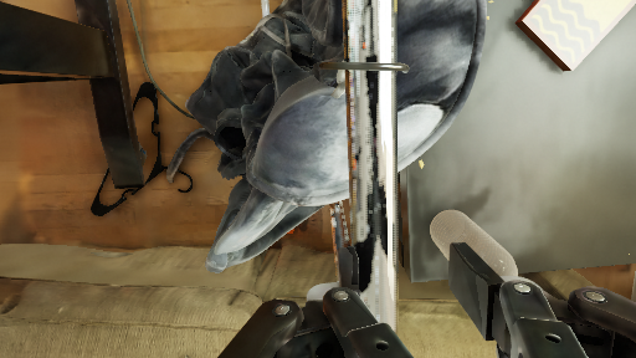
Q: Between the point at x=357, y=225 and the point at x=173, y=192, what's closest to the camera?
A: point at x=357, y=225
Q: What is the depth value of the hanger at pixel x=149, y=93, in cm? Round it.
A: 97
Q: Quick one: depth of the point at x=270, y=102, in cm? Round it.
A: 78
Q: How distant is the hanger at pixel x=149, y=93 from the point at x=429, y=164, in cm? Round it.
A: 76
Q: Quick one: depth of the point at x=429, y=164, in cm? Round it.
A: 57
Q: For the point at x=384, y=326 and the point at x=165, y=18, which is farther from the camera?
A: point at x=165, y=18
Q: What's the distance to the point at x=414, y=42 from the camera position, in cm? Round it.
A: 23
